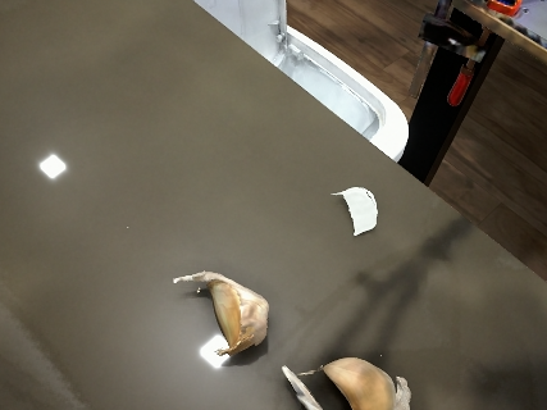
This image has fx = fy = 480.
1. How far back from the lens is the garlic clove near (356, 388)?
approximately 17.6 cm
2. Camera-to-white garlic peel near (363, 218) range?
approximately 23.0 cm
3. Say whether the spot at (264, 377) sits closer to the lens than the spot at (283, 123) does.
yes
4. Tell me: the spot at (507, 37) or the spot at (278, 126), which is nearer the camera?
the spot at (278, 126)
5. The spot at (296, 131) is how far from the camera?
approximately 26.4 cm
